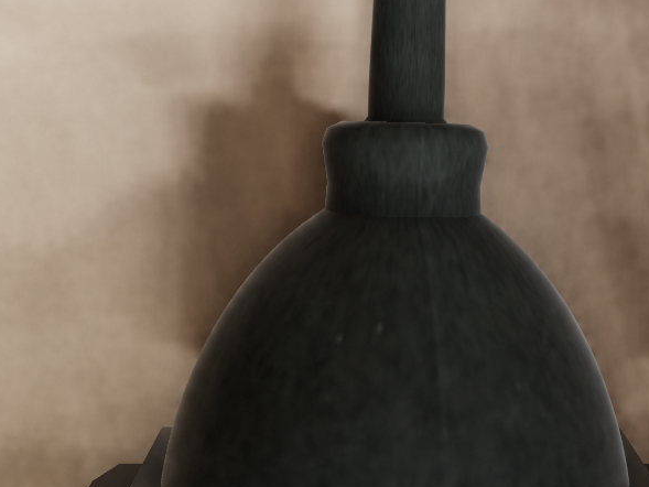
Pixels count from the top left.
Give the 3D distance separating point (518, 261) and the black air blower at (325, 444). [m] Tell me briefly. Around 0.029 m.
At what distance from the camera does point (521, 412) appear (m)? Tell me briefly. Depth: 0.096 m.
What's the distance to point (563, 480) from the camera position (m)? Tell me briefly. Roughly 0.097 m from the viewpoint.
In terms of distance to the camera, which is greater: point (518, 261) or point (98, 51)? Tell me briefly. The more distant is point (98, 51).
Camera-to-point (562, 447) range (m)? Tell me briefly. Somewhere near 0.098 m.
is the camera less than 0.2 m away from the black air blower at (325, 444)
Reply YES or NO. YES.
Compute the depth of point (447, 227) in camera coordinates. [m] Tell me briefly. Point (447, 227) sits about 0.106 m away.
